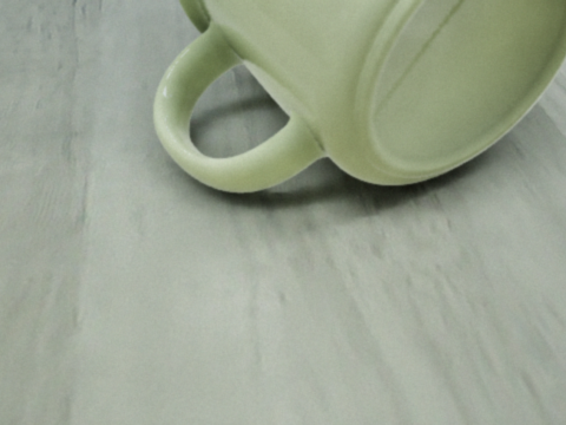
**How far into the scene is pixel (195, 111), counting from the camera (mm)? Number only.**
212

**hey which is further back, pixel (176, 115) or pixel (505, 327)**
pixel (176, 115)

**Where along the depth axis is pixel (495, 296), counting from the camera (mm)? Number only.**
151

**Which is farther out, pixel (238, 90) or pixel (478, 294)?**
pixel (238, 90)

